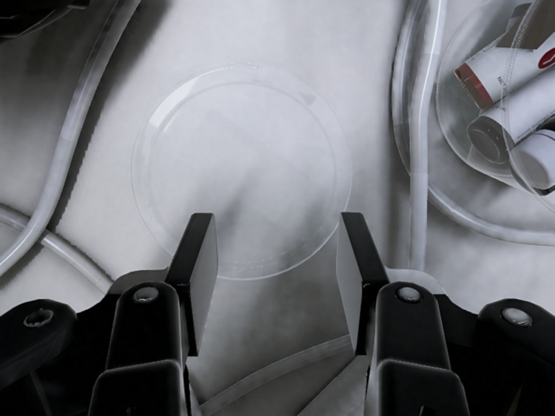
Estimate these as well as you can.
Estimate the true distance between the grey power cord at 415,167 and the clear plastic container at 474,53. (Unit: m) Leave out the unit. 0.055
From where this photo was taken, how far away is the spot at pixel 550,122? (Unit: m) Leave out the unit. 0.166
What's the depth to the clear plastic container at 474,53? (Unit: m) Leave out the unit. 0.176
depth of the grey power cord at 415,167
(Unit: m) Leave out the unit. 0.185
